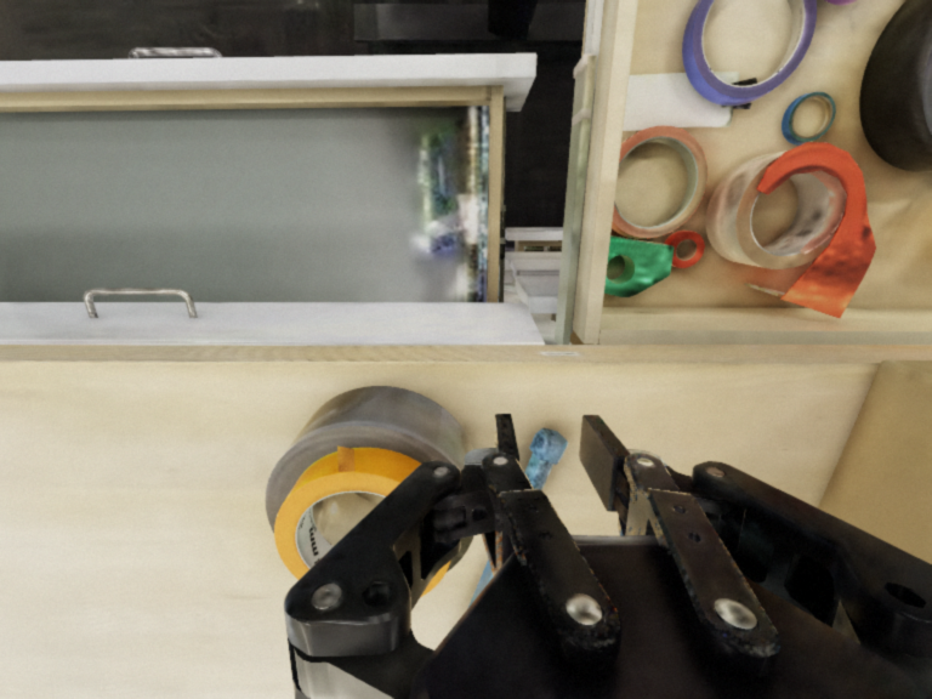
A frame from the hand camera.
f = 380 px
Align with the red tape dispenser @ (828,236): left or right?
For the red tape dispenser @ (828,236), it's right.
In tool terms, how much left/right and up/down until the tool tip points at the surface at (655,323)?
5.1 in to the right and 0.7 in up, then it's aligned.
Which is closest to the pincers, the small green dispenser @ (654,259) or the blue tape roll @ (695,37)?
The small green dispenser.
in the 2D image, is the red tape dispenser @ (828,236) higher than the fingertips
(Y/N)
Y.
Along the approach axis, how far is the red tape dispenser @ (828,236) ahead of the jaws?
Estimated 6.8 in.
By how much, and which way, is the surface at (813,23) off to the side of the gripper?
It's 9.0 in to the right.
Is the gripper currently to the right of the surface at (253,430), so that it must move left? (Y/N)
Y
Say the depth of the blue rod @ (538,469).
I'd say 10.3 in.
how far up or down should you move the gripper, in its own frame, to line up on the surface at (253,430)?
The TCP, moving up or down in gripper coordinates to center on the surface at (253,430), needs to go 1.9 in down.
